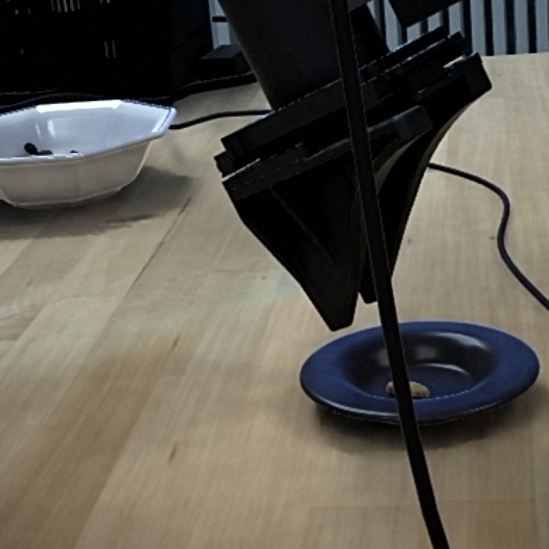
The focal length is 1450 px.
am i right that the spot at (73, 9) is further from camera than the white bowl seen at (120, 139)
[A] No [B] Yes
B
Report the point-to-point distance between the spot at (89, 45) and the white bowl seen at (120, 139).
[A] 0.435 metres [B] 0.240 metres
B
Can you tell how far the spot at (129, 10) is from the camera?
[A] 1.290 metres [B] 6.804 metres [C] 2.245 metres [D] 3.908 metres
A
